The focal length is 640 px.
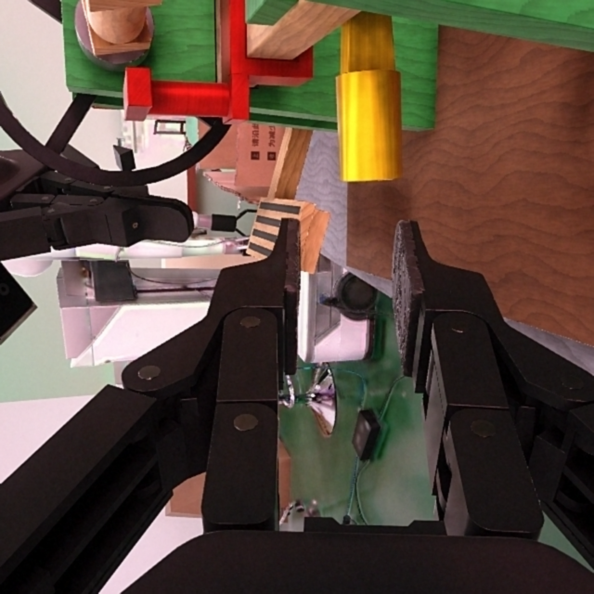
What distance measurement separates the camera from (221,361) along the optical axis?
0.109 metres

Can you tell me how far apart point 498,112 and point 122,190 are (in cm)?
19.9

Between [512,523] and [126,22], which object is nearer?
[512,523]

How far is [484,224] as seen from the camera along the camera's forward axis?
255mm

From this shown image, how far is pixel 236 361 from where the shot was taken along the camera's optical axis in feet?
0.358

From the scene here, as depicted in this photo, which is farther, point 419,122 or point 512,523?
point 419,122

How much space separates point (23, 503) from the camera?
83 millimetres

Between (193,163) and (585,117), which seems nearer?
(585,117)

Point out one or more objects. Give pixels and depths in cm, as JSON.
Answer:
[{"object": "flywheel", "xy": [8, 119], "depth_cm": 26.4}, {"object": "yellow peg", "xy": [365, 52], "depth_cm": 16.6}]

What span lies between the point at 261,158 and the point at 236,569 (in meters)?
0.551

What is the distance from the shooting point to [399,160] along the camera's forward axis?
0.567 ft

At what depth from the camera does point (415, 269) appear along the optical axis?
136 mm

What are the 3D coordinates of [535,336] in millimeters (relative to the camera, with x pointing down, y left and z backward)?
(15, -92, -245)

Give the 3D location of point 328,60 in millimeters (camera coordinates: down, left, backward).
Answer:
(-101, -13, -272)

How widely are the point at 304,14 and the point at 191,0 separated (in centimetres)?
11.6

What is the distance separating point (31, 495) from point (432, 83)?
0.255 meters

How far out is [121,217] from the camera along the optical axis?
0.325 m

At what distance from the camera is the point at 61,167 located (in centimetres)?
27.2
